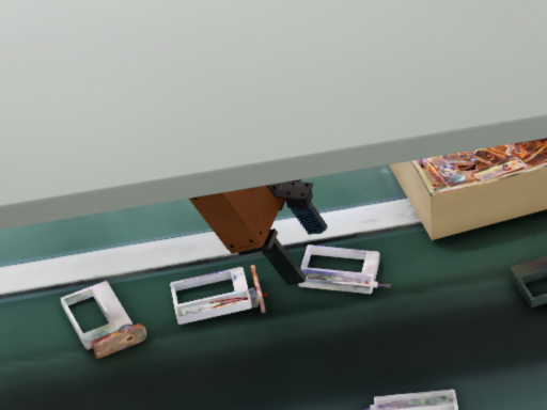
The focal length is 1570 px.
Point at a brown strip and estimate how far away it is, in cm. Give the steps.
Location: (139, 334)
Edges: (94, 350), (146, 330)
Apparent span = √((146 − 94)² + (350 − 330)²) = 56 px
True span ≈ 6.3 cm
Distance from the camera = focal length × true span / apparent span = 1570 × 6.3 / 56 = 176.6 cm
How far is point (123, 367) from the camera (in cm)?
173.9
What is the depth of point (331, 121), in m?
1.27
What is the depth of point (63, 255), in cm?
187.2
